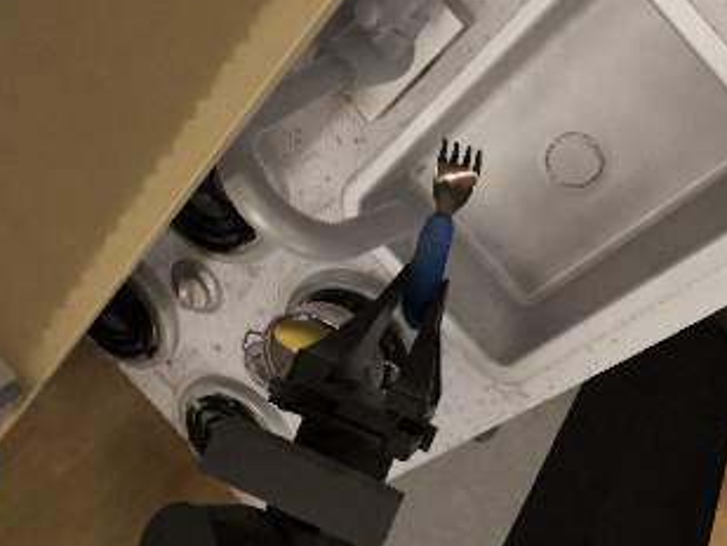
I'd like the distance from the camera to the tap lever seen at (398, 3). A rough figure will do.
The depth is 38 cm.
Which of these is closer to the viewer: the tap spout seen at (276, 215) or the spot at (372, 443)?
The tap spout seen at (276, 215) is nearer the lens.
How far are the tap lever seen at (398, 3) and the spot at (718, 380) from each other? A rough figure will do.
Around 84 cm, point to point.
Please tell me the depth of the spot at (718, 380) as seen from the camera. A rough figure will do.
The depth is 104 cm.
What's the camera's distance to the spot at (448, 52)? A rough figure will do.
About 48 cm from the camera.
